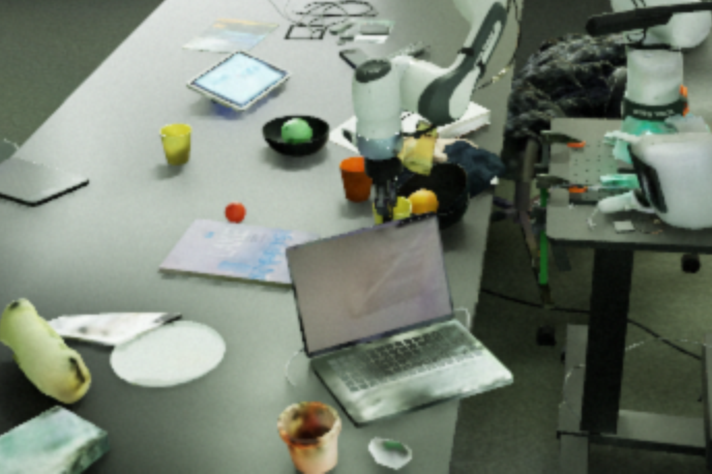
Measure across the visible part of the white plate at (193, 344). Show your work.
True size ≈ 21.2 cm
Edge pixels: (120, 377), (219, 335)
Size in the image = √((219 - 120)² + (377 - 335)²) = 108 px
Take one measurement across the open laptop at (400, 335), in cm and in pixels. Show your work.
True size ≈ 35.7 cm
Edge pixels: (368, 227), (422, 409)
Size in the image = √((422 - 368)² + (409 - 227)²) = 190 px
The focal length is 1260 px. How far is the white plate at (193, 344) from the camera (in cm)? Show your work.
Distance from the camera = focal length × true size / size in the image = 1260 × 21.2 / 108 = 247.3 cm
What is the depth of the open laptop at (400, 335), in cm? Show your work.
Distance from the camera = focal length × true size / size in the image = 1260 × 35.7 / 190 = 236.7 cm
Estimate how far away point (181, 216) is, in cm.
283.7
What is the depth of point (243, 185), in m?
2.954
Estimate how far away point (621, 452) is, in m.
3.120
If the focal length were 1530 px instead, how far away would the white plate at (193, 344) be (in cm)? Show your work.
Distance from the camera = focal length × true size / size in the image = 1530 × 21.2 / 108 = 300.3 cm
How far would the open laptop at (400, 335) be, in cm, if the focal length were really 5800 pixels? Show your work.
Distance from the camera = focal length × true size / size in the image = 5800 × 35.7 / 190 = 1089.8 cm
